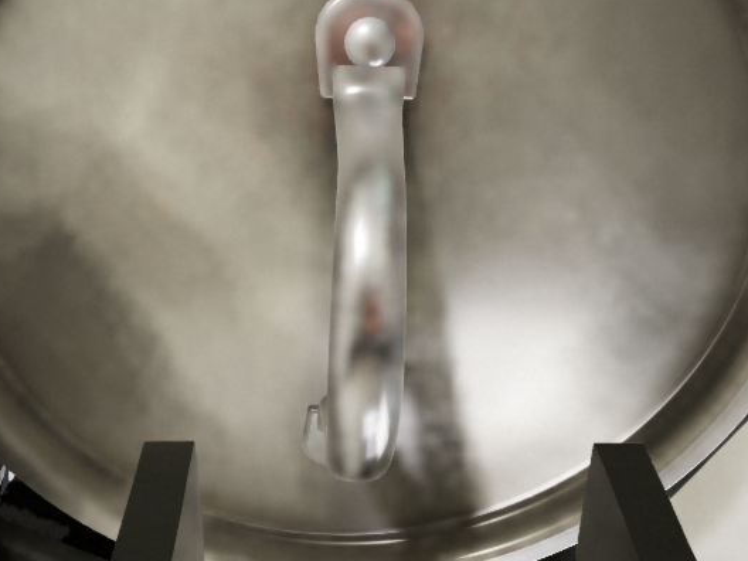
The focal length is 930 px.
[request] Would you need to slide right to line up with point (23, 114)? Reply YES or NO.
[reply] NO
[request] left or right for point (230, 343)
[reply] left
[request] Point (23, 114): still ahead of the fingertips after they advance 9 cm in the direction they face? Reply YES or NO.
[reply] NO
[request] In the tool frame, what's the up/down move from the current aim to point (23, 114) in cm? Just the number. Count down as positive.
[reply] -3.0
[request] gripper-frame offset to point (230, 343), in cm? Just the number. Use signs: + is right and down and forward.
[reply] (-2.8, 1.6, 5.9)
